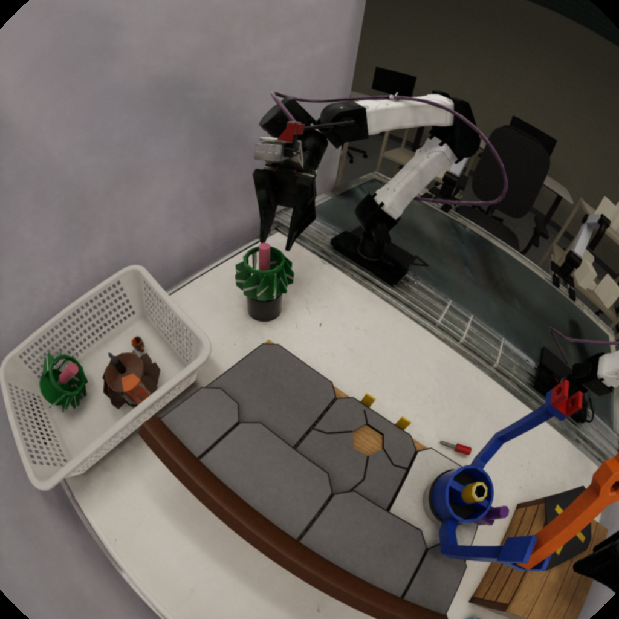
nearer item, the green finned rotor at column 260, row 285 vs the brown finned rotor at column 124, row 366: brown finned rotor
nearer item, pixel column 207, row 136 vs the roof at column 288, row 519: roof at column 288, row 519
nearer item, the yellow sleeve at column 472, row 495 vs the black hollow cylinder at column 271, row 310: yellow sleeve
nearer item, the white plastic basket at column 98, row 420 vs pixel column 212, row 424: pixel column 212, row 424
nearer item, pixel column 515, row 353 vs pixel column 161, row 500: pixel column 161, row 500
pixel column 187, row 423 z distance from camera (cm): 26.5
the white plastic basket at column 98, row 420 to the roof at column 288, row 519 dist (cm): 36.9
